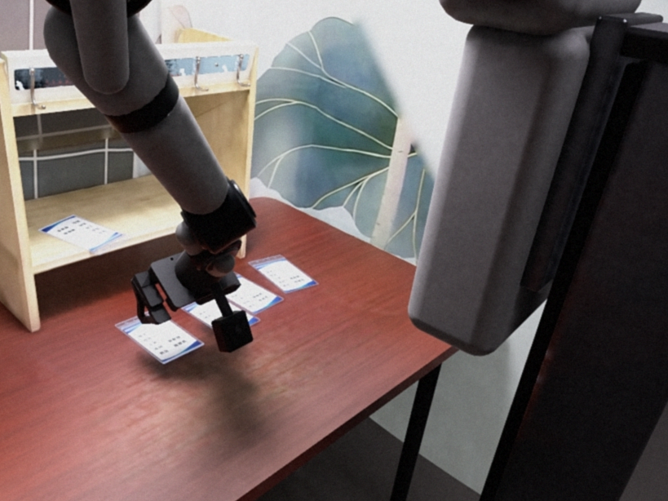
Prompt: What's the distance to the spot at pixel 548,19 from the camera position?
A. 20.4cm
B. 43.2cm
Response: B.

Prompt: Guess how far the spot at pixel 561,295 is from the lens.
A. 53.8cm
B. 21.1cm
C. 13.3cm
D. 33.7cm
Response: A.

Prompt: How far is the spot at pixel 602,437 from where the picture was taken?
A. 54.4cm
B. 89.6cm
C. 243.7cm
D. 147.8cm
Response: A.

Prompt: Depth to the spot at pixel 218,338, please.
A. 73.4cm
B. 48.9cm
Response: A.

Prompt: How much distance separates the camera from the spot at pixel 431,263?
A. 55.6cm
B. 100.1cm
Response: A.

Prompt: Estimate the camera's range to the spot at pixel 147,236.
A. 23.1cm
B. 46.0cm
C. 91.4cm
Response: C.

